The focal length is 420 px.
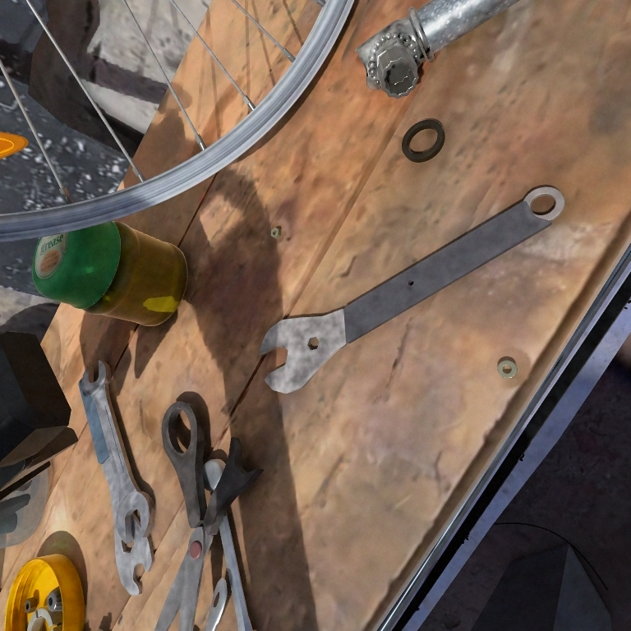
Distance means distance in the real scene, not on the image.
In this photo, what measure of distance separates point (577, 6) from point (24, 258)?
1.778ft

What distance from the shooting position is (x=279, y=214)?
0.315 metres

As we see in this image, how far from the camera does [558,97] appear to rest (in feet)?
0.734

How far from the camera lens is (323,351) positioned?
265mm

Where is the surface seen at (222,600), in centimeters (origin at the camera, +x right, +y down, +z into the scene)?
(-5.6, 17.1, 25.3)

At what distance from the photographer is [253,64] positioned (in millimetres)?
370

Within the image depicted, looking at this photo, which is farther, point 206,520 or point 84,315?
point 84,315

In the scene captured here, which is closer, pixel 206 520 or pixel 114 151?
pixel 206 520

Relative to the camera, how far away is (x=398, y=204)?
0.262 m

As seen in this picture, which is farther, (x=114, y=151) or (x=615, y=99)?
(x=114, y=151)

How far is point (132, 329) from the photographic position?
0.383 m

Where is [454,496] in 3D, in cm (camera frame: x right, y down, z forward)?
(6.9, 9.0, 21.0)

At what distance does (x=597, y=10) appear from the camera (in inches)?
8.75

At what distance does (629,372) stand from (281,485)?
1.003 metres

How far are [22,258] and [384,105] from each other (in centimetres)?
43.0

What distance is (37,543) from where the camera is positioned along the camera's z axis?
1.286ft

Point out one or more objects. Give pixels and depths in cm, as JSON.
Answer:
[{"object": "silver ratchet wrench", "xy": [238, 595], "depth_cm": 25.7}, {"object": "silver bicycle wheel", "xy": [341, 10], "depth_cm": 30.2}, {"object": "small jar", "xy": [153, 293], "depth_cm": 32.8}, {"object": "scissors", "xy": [185, 577], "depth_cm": 26.0}, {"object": "silver double open end wrench", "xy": [108, 421], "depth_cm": 36.0}, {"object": "dark handled cone wrench", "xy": [346, 332], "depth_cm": 25.8}]

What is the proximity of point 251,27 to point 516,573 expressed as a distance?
1053mm
